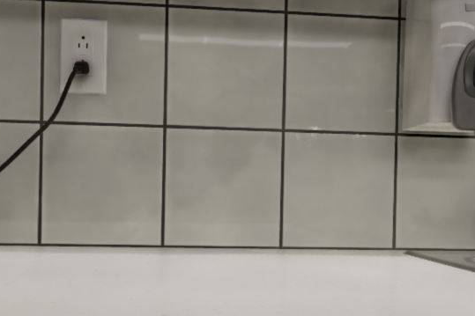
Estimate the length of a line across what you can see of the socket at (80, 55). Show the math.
Actual size ≈ 7.6 cm
Edge pixels: (60, 55), (107, 56)
Apparent size = √((107 - 60)² + (56 - 55)²) = 47 px
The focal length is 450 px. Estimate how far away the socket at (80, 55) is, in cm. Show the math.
Distance = focal length · actual size / apparent size = 450 · 7.6 / 47 = 72.8 cm
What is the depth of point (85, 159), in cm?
73.6
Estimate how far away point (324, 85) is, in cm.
76.8
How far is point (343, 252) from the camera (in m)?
0.740
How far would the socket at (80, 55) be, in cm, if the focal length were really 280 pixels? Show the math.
Distance = focal length · actual size / apparent size = 280 · 7.6 / 47 = 45.3 cm
